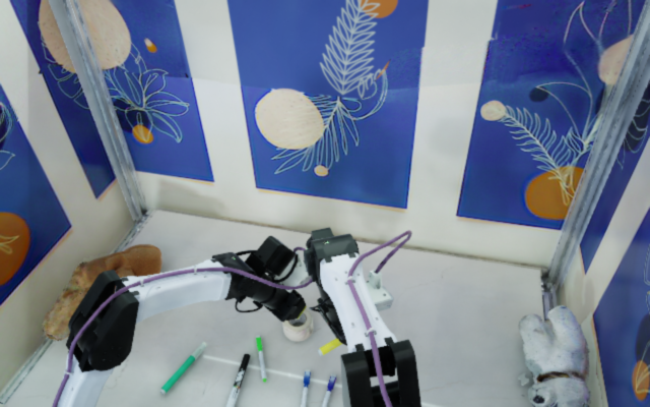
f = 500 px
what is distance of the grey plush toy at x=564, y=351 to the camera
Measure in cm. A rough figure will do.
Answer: Estimated at 98 centimeters.
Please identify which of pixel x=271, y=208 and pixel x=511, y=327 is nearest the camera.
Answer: Pixel x=511, y=327, I think.
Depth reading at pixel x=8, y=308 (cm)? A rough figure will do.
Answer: 113 centimeters from the camera.
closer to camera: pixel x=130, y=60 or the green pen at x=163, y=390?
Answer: That's the green pen at x=163, y=390.
